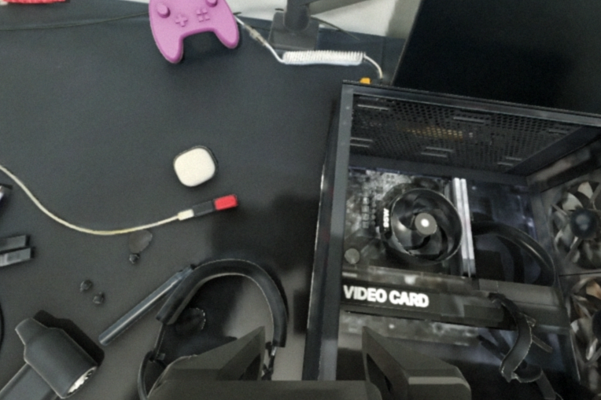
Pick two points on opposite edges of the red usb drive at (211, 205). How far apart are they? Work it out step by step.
Physical size ≈ 6.5 cm
Opposite edges: (192, 211), (236, 199)
Apparent size = sqrt((236 - 192)^2 + (211 - 199)^2) = 46 px
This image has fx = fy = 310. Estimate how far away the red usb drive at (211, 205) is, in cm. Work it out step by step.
Distance from the camera = focal length * physical size / apparent size = 310 * 6.5 / 46 = 43.8 cm
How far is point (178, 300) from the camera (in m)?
0.382
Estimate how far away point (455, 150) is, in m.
0.460
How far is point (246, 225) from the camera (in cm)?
46.4
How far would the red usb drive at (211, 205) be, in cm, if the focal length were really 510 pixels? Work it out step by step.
Distance from the camera = focal length * physical size / apparent size = 510 * 6.5 / 46 = 72.1 cm
